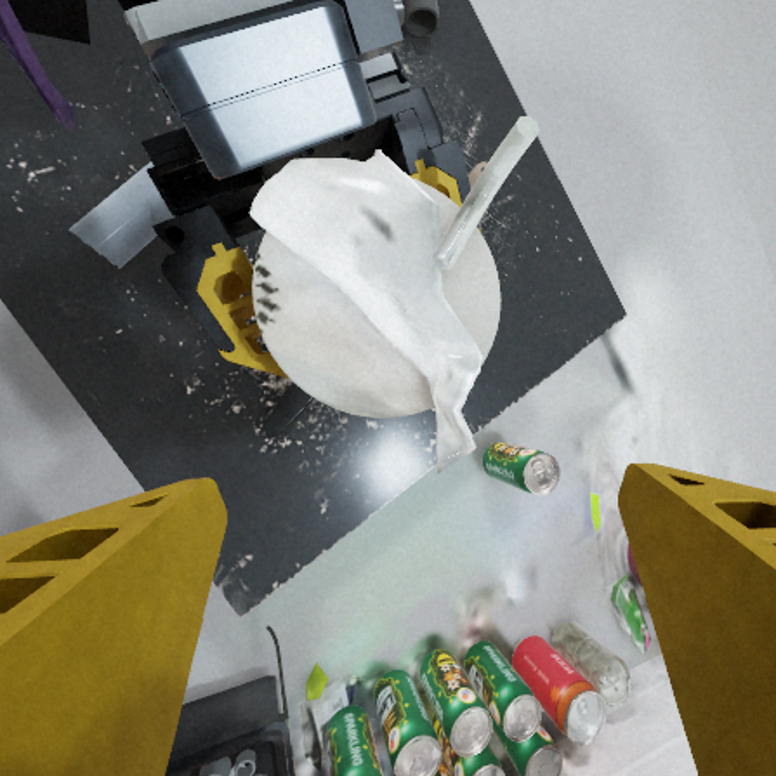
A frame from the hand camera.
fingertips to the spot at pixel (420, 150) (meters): 0.130
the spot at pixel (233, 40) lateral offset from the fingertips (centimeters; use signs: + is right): -3.6
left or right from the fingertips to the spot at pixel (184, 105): left
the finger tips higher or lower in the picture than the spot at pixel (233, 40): lower
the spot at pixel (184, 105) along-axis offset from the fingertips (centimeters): 3.3
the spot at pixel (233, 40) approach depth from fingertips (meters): 0.036
